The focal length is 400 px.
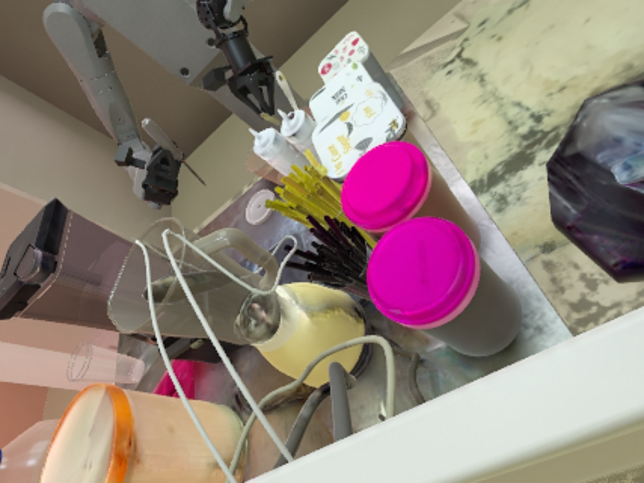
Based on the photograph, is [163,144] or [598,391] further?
[163,144]

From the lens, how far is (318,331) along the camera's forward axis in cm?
61.2

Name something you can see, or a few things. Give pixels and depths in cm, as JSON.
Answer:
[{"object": "clear cup", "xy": [76, 364], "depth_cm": 100.3}]

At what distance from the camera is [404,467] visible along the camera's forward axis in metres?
0.175

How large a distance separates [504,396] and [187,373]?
0.866 meters

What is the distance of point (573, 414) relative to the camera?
0.480ft

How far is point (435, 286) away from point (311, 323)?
0.832 feet

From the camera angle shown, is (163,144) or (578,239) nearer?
(578,239)

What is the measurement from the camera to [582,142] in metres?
0.566

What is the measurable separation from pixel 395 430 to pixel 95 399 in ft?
2.092

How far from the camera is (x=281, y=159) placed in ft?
2.517

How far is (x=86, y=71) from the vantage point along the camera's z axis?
1.153m

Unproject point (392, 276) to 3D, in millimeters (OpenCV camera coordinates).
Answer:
(79, 39, 442)

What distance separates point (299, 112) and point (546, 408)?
656mm

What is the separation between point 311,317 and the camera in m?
0.611

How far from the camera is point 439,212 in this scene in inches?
20.16

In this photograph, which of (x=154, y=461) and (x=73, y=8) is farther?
(x=73, y=8)

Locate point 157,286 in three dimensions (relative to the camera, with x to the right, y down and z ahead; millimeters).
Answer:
(-189, 51, 450)
